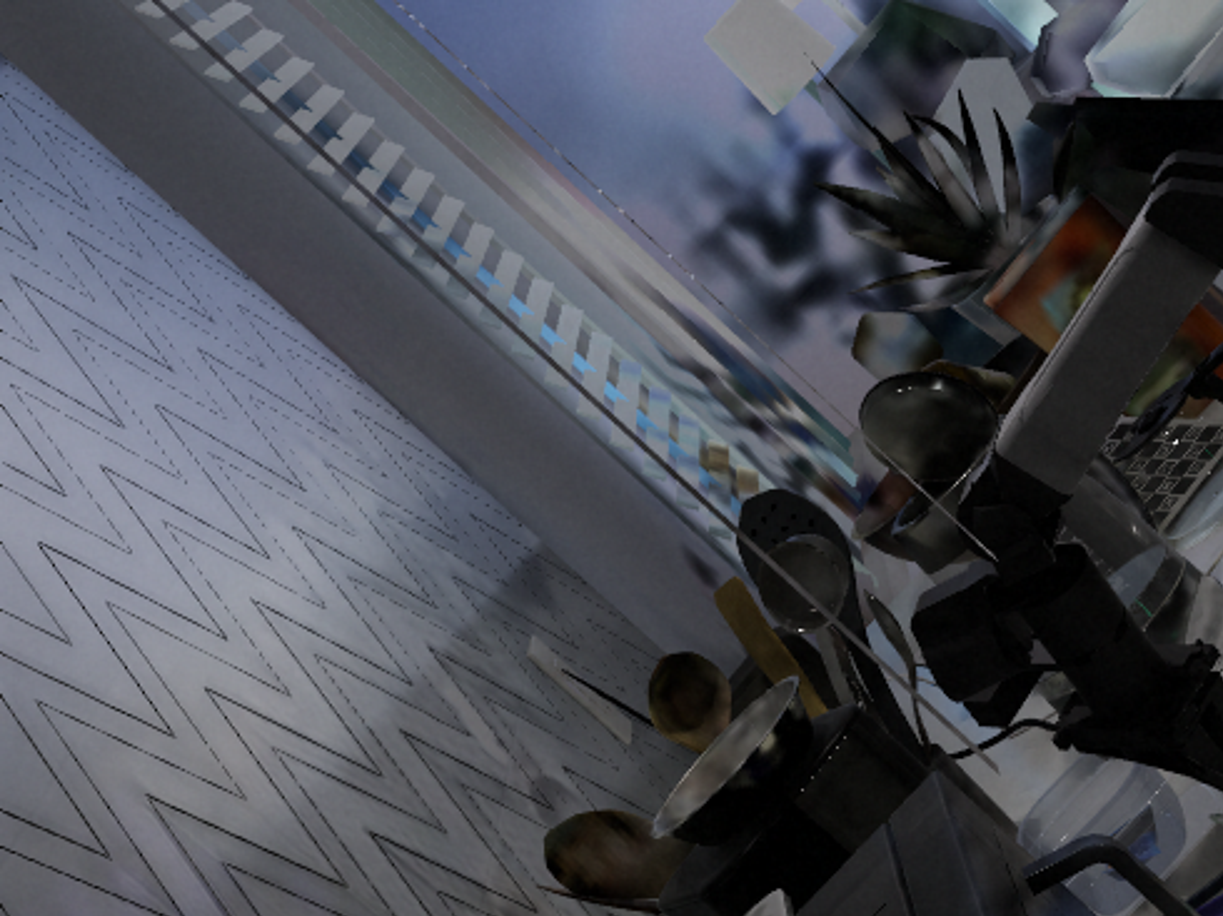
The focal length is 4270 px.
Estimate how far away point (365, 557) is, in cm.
356.1
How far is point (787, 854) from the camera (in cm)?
266.5
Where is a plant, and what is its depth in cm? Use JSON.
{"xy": [982, 240], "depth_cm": 417.0}
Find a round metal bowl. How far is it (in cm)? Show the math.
Location: (757, 735)
Edges: (681, 839), (803, 702)
Apparent size = √((803 - 681)² + (839 - 702)²) = 183 px
True size ≈ 11.6 cm
Distance from the camera = focal length × true size / apparent size = 4270 × 11.6 / 183 = 270.7 cm
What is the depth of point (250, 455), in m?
3.54
